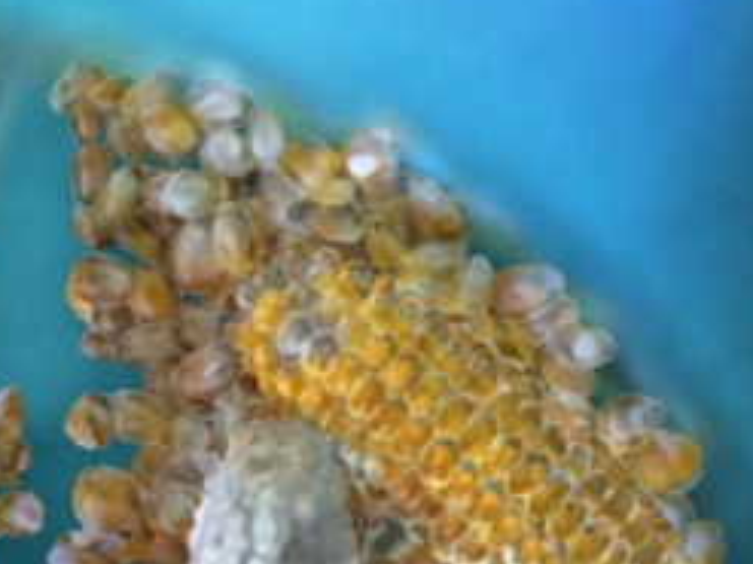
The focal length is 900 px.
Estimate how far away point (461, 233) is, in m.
0.140
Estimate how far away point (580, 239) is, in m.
0.127
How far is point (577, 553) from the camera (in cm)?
10.9
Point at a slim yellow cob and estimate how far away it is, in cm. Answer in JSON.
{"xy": [422, 370], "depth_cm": 11.5}
